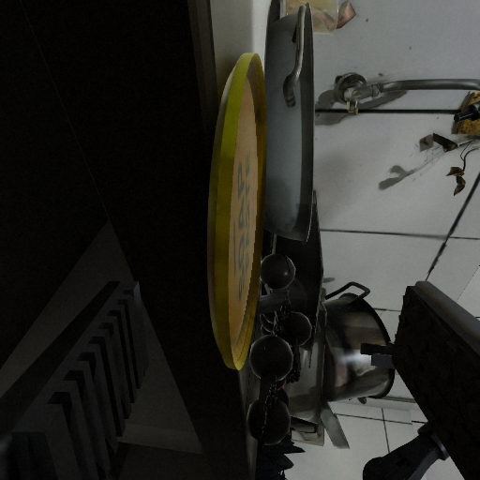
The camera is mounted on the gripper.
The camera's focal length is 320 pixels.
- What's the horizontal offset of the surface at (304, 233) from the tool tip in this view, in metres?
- right: 0.079 metres
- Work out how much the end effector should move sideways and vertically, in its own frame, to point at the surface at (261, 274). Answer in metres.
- right: 0.013 metres / down: 0.092 metres
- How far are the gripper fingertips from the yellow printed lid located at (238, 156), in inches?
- about 2.3 inches
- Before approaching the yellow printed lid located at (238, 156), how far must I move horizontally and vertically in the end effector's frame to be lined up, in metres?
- left: 0.007 metres / up: 0.035 metres
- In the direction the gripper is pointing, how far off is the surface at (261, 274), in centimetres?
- about 21.0 centimetres
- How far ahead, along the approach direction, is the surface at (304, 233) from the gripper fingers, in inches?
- about 13.3 inches
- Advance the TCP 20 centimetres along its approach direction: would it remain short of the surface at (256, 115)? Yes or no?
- no
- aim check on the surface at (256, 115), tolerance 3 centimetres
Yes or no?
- no
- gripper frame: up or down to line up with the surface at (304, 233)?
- down
